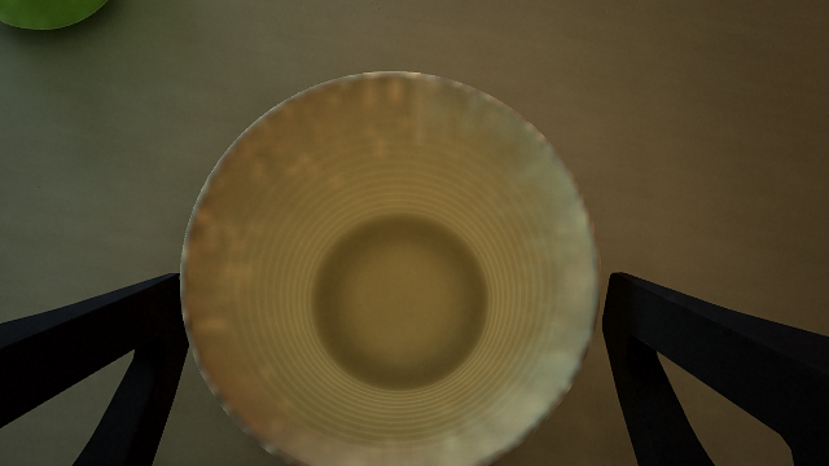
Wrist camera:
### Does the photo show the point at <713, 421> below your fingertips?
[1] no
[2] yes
2

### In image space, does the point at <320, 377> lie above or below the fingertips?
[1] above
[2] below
2

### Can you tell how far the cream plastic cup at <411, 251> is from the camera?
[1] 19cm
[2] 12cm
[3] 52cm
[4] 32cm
1

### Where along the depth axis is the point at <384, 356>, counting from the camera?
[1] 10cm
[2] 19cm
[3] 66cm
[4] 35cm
2

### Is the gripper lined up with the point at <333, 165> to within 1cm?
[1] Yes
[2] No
2

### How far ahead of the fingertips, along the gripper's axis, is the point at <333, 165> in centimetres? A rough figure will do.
3cm

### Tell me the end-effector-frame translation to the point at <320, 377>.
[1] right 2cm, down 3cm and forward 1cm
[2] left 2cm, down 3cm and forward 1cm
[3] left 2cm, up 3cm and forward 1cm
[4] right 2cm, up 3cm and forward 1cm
2

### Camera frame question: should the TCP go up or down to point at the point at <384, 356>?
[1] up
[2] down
2

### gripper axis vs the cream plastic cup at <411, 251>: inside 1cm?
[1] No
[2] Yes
1

